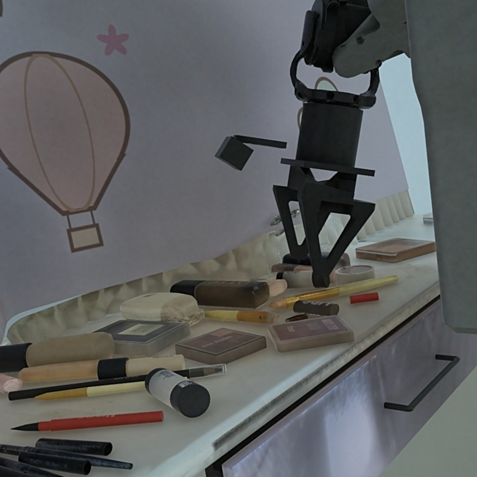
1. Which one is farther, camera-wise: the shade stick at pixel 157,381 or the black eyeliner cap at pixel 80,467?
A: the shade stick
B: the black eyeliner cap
A: the shade stick
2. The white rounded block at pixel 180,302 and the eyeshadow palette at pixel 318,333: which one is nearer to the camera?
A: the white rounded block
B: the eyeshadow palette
B: the eyeshadow palette
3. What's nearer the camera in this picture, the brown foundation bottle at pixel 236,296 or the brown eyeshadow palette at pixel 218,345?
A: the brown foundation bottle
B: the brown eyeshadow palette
B: the brown eyeshadow palette
